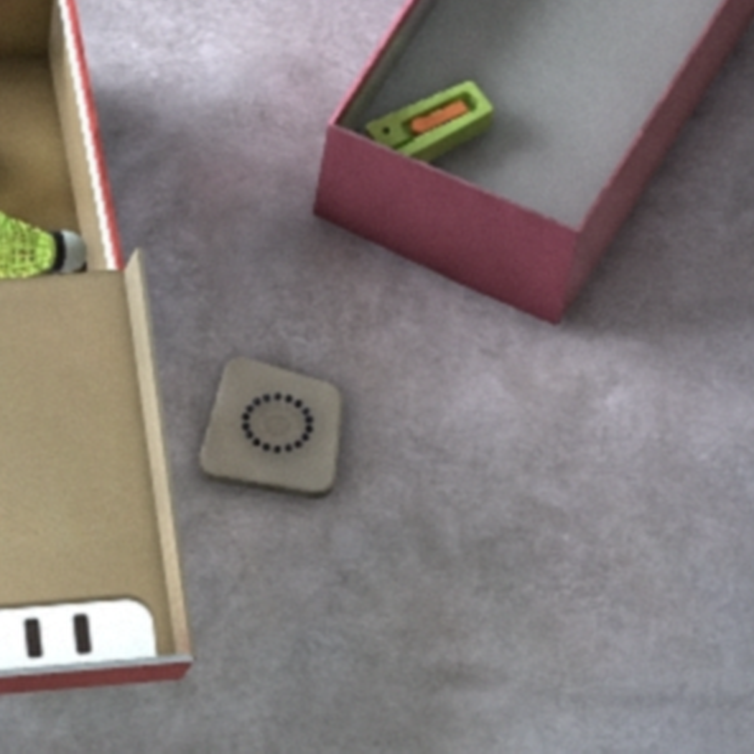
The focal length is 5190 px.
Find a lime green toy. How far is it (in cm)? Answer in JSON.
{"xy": [429, 141], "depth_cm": 295.8}
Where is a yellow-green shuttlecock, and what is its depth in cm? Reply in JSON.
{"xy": [54, 245], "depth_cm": 294.2}
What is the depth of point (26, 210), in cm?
298.2
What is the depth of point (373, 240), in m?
2.989
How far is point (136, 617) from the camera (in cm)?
275.1
